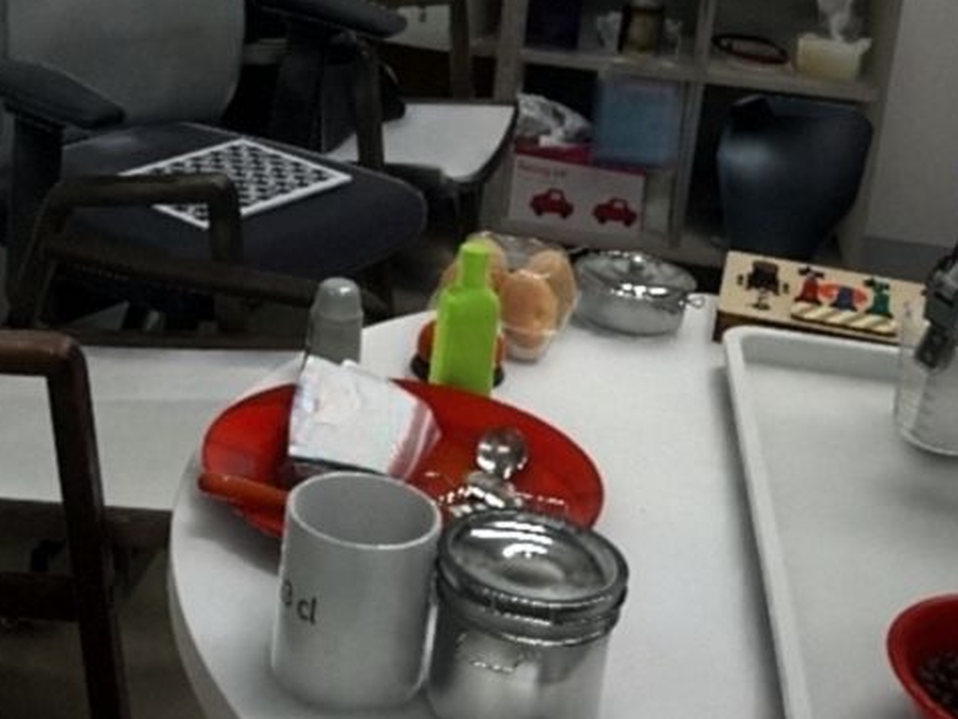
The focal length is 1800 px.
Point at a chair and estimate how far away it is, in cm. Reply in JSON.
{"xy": [79, 413], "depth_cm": 161.2}
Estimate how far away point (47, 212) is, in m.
2.134
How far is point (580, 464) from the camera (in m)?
1.176
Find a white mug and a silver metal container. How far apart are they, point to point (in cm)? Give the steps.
White mug: pixel (351, 574), depth ≈ 90.9 cm
Silver metal container: pixel (488, 689), depth ≈ 90.5 cm
Offset in the image plane ≈ 8.9 cm
Depth offset = 90.9 − 90.5 = 0.4 cm
Straight-line distance = √(offset in the image plane² + depth offset²) = √(8.9² + 0.4²) = 8.9 cm
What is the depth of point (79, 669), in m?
2.206
